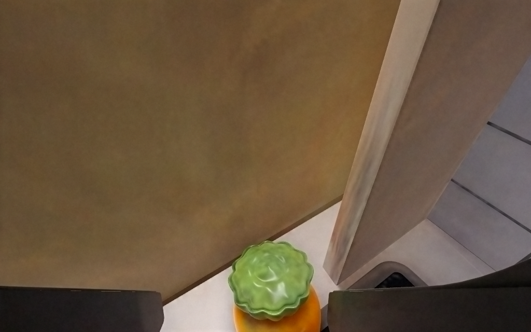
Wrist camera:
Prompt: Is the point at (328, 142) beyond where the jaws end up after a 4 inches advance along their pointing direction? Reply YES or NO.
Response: NO

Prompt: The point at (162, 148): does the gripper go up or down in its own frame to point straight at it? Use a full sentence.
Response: In the gripper's frame, the vertical direction toward the point at (162, 148) is up.

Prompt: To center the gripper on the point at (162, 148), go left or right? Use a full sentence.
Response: The lateral correction needed for the point at (162, 148) is to the left.

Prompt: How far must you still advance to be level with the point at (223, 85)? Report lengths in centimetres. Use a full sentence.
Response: Projected onto the approach axis, the distance from the fingertips to the point at (223, 85) comes to 1.8 centimetres.

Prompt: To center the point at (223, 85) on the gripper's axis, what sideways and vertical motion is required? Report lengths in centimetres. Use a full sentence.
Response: The in-plane displacement from the gripper axis to the point at (223, 85) amounts to 0.7 centimetres left and 6.9 centimetres up.

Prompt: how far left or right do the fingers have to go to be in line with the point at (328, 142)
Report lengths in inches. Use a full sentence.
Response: With respect to the gripper tips, the lateral displacement of the point at (328, 142) is 1.5 inches right.

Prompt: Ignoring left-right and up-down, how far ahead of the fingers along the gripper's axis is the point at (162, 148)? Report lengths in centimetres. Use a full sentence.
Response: Along the gripper's pointing direction, the point at (162, 148) lies ahead of the fingertips by 1.3 centimetres.

